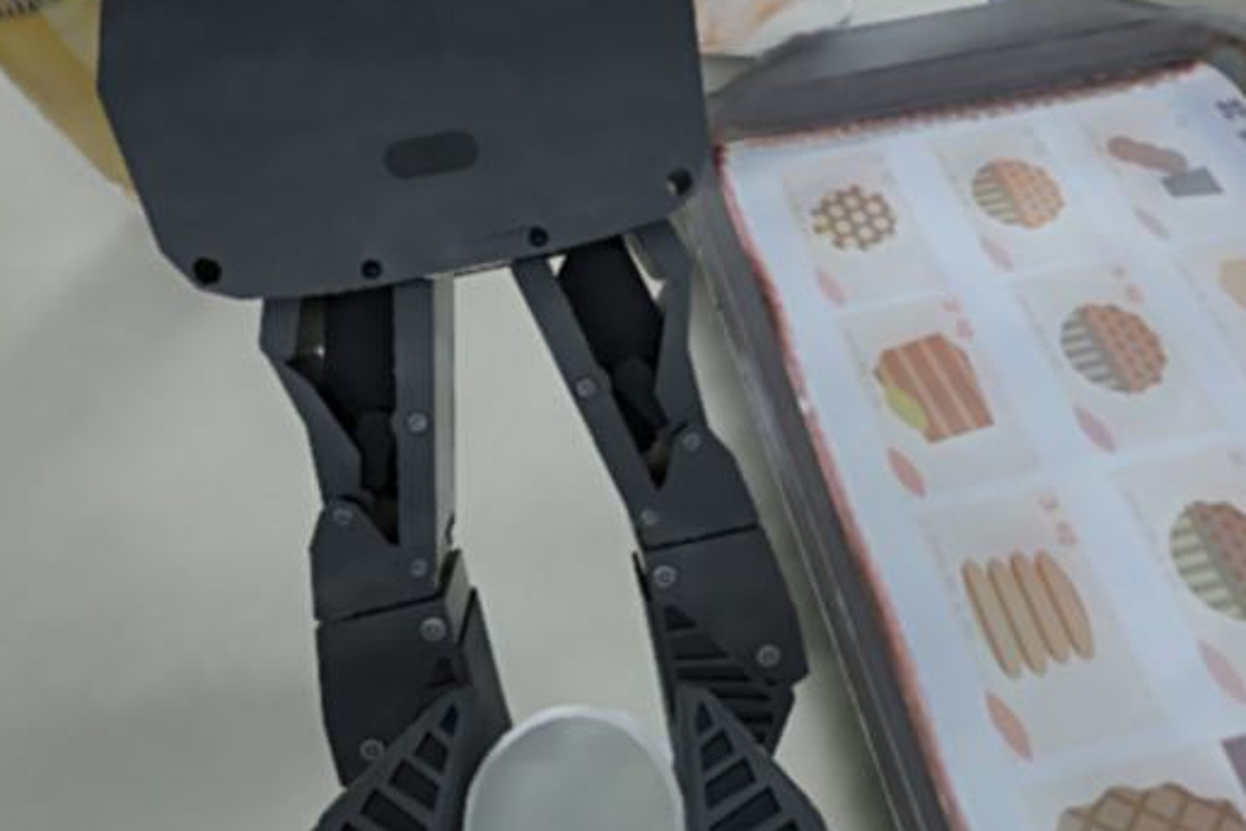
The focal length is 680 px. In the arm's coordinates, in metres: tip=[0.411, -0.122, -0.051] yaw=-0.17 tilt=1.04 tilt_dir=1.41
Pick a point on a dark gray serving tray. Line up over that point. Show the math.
Dark gray serving tray: at (1121, 35)
Where the gripper would land: (584, 740)
Gap right in the picture: about 0.240 m
Gap up in the picture: about 0.307 m
Picture right, in the arm's axes = (cos(yaw), sin(yaw)) = (cos(-0.17), sin(-0.17)) = (0.986, -0.169)
Picture up, in the arm's axes = (-sin(yaw), cos(yaw)) = (0.169, 0.986)
Move = gap right * picture right + gap up * picture up = 0.240 * (0.986, -0.169) + 0.307 * (0.169, 0.986) = (0.289, 0.262) m
Goal = tip + move = (0.411, -0.122) + (0.289, 0.262) = (0.700, 0.140) m
Length of the move = sqrt(0.289^2 + 0.262^2) = 0.390 m
Lined up before the move (within 0.02 m)? 0.390 >= 0.02, so no
